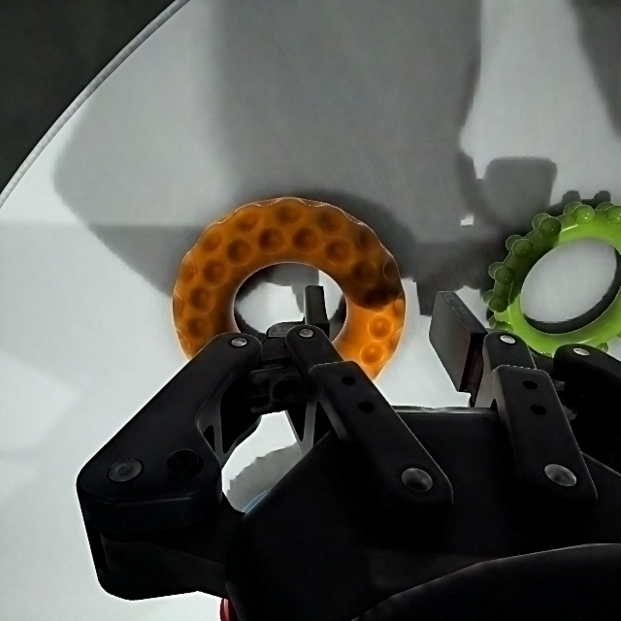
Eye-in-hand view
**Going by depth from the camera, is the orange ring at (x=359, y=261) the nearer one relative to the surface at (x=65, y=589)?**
Yes

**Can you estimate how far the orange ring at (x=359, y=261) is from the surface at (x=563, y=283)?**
I'd say 3.7 inches.

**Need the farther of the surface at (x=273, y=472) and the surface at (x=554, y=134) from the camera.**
The surface at (x=273, y=472) sits farther back.

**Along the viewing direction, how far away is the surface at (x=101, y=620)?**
Close to 10.6 inches.

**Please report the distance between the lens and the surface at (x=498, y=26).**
Maybe 5.5 inches.

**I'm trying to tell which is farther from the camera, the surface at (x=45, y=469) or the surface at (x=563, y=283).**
Probably the surface at (x=45, y=469).

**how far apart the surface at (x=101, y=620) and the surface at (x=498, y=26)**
roughly 14.4 inches

